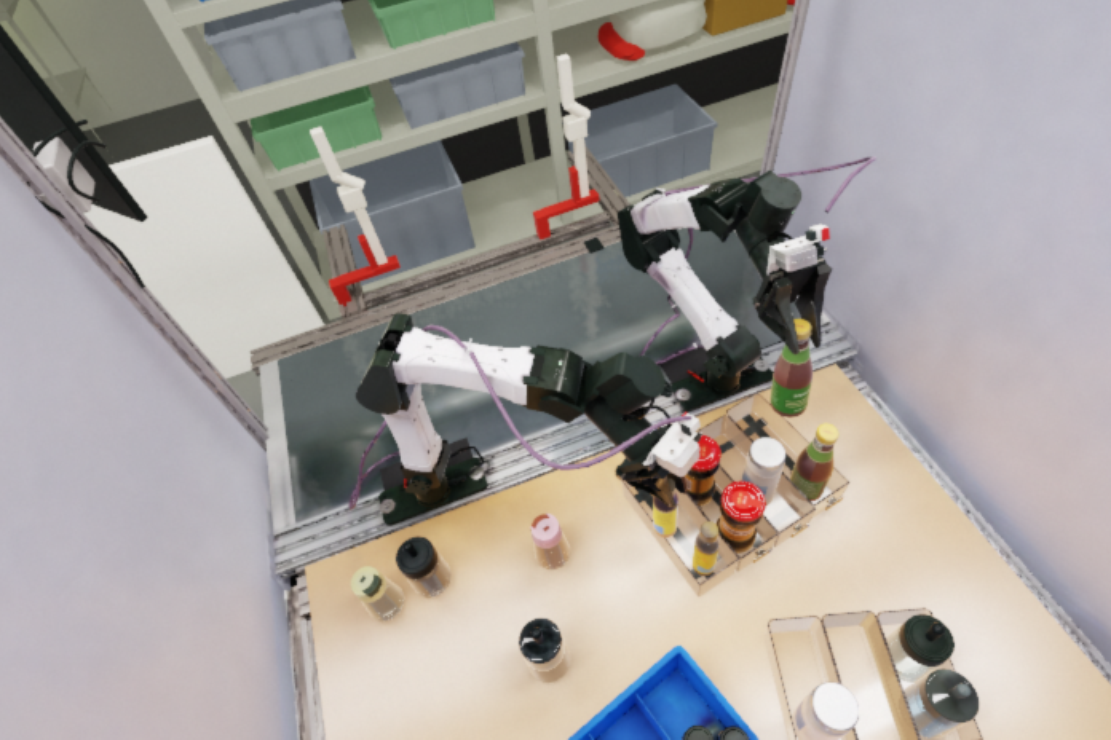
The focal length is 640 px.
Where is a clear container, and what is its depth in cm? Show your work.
Pixel: (936, 694)
Opposite edges: (913, 716), (973, 686)
Span in pixels = sqrt((973 - 913)^2 + (716 - 686)^2) = 67 px
Actual span ≈ 9.0 cm
Distance = focal length * actual span / span in pixels = 640 * 9.0 / 67 = 86.0 cm
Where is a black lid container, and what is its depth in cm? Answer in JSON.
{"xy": [441, 576], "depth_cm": 106.4}
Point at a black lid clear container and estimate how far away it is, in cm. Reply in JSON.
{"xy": [541, 646], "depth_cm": 91.6}
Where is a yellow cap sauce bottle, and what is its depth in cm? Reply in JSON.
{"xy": [789, 399], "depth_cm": 101.6}
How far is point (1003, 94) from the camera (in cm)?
84.9
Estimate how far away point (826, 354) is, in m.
1.321
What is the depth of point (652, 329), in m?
1.413
